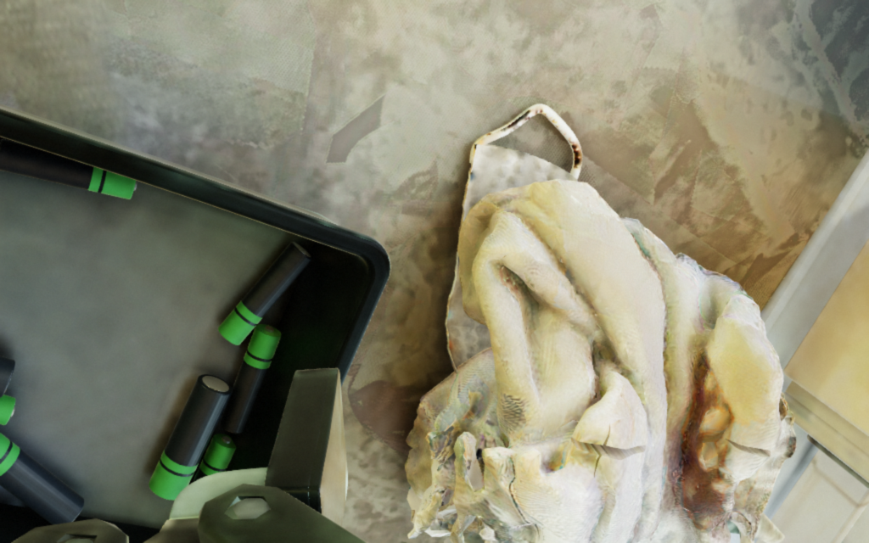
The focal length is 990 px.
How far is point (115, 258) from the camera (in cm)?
35.3
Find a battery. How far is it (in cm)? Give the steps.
Position in the image: (236, 402)
Edges: (229, 431), (270, 325)
Size in pixels = sqrt((270 - 229)**2 + (431 - 325)**2) = 114 px
True size ~ 4.5 cm
Depth = focal length * true size / size in pixels = 990 * 4.5 / 114 = 39.1 cm
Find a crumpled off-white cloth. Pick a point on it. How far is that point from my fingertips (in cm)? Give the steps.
Where the fingertips would meet: pixel (594, 377), depth ~ 17.2 cm
Crumpled off-white cloth: pixel (636, 338), depth ~ 35.9 cm
Ahead = object depth - fingertip depth = 35.9 - 17.2 = 18.7 cm
Right of the fingertips ~ 4.6 cm
Down from the fingertips ~ 0.6 cm
Distance = sqrt(ahead**2 + right**2 + down**2) = sqrt(18.7**2 + 4.6**2 + 0.6**2) = 19.3 cm
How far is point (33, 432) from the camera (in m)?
0.368
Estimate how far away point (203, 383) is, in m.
0.372
